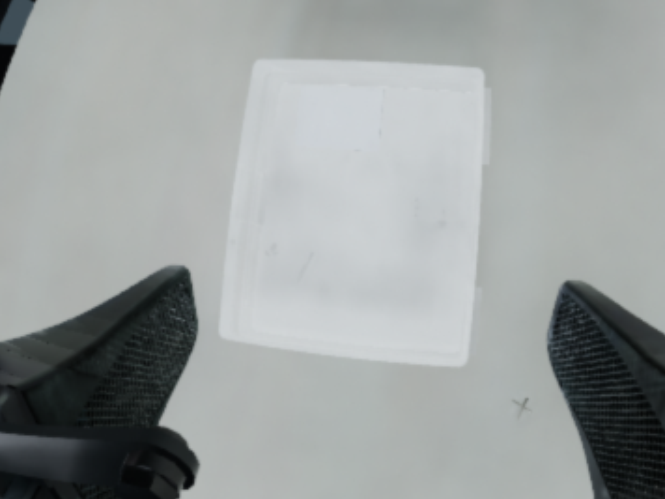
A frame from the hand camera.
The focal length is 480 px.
Looking at this photo, is pixel x=421, y=451 farther from the camera than pixel x=30, y=178?
Answer:
No
How far from the camera would you say the white rectangular case at x=396, y=227 is (mm)? Tell me briefly.
Answer:
Around 161 mm.
Find the distance between the white rectangular case at x=396, y=227 and pixel x=290, y=494. In mm, please. Answer in a sentence.
Answer:
The distance is about 126 mm.
Please give distance of pixel x=421, y=451 from pixel x=507, y=120. In mm, please. Tell me briefly.
Answer:
~141 mm
Next: pixel x=40, y=58 or pixel x=290, y=494, which is closer to the camera? Tell me briefly.
Answer:
Going with pixel x=290, y=494.
How far does the camera sit from pixel x=561, y=462 (mm)? Answer in a sentence.
Answer:
Its depth is about 172 mm.
